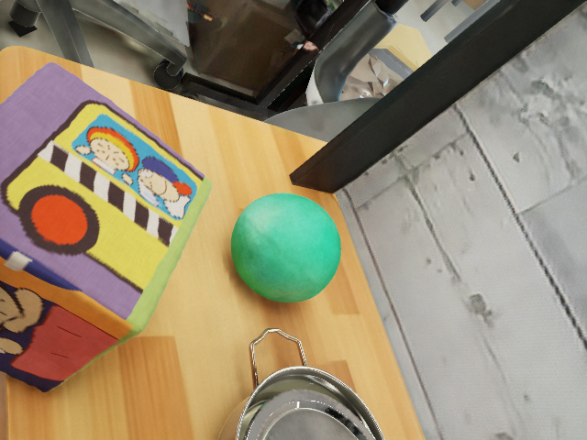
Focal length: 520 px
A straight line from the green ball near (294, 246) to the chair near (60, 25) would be 34.0 inches long.
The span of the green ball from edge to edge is 2.4 inches.
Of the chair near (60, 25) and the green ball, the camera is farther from the chair.
